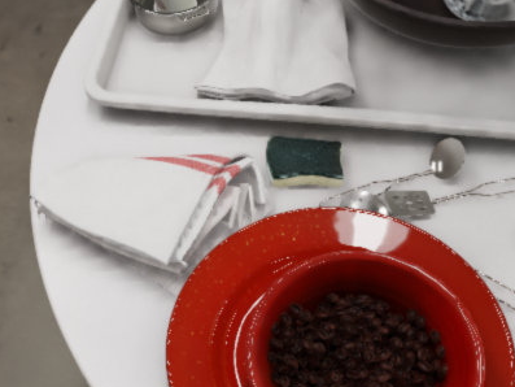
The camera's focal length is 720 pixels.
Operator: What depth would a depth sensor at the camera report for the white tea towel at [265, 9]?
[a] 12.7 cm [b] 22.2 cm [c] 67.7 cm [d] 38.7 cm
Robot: c
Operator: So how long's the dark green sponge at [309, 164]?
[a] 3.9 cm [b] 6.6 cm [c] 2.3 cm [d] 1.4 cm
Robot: b
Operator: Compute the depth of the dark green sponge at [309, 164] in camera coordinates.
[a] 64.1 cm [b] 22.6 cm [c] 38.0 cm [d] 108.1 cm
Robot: a
